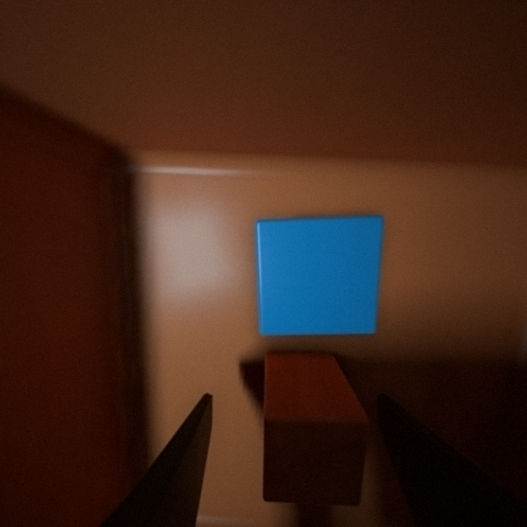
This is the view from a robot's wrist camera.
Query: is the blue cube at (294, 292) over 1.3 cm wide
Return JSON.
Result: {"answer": true}
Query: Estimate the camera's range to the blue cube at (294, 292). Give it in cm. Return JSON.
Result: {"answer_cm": 4.3}
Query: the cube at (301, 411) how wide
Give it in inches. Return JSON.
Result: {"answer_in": 1.1}
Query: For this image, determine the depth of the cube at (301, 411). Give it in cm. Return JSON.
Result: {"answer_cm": 5.0}
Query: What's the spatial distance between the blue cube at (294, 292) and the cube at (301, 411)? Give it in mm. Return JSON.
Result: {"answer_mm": 36}
